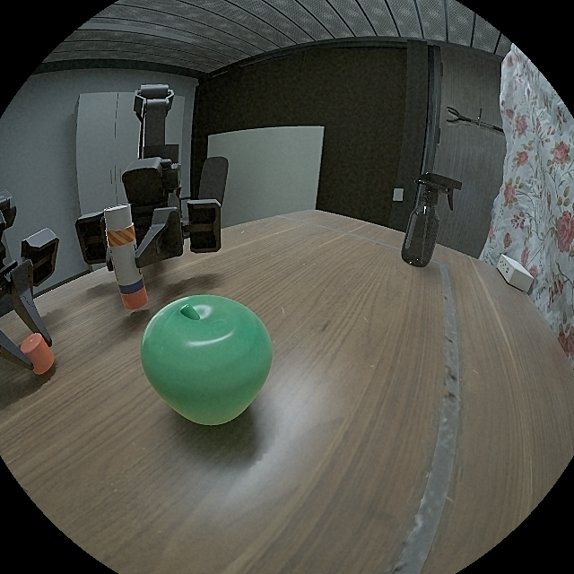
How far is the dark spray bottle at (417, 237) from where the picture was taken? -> 36.0 cm
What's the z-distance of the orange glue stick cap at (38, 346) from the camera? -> 10.1 cm
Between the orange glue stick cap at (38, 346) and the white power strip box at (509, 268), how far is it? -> 82.0 cm
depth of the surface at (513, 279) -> 36.6 cm
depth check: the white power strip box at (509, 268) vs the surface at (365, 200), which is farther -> the surface at (365, 200)
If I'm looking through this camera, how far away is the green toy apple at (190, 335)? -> 8.9 cm
